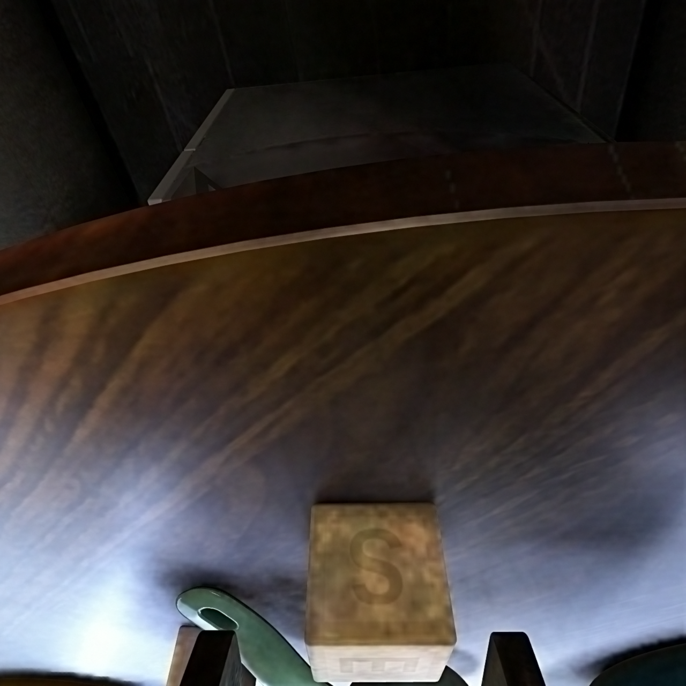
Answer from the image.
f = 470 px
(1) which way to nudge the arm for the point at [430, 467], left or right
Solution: Right, I think.
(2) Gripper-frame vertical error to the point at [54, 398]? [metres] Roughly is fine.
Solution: You'd move 0.06 m up.
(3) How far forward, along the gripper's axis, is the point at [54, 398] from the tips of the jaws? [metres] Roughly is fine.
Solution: Around 0.01 m to go.
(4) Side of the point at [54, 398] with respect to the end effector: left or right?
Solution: Left, I think.
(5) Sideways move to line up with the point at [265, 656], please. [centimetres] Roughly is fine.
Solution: It's 3 cm to the left.
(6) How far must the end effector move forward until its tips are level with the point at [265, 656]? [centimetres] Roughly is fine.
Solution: I'd say 3 cm.
